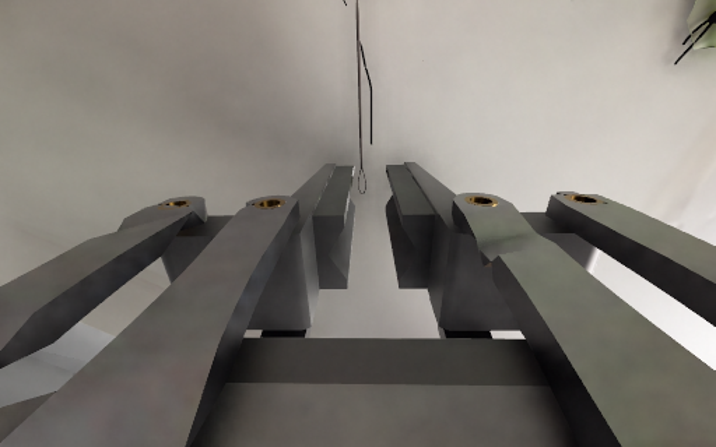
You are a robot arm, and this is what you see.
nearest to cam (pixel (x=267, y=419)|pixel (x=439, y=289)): pixel (x=267, y=419)
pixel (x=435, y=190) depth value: 3in
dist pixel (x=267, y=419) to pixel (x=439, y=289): 2in
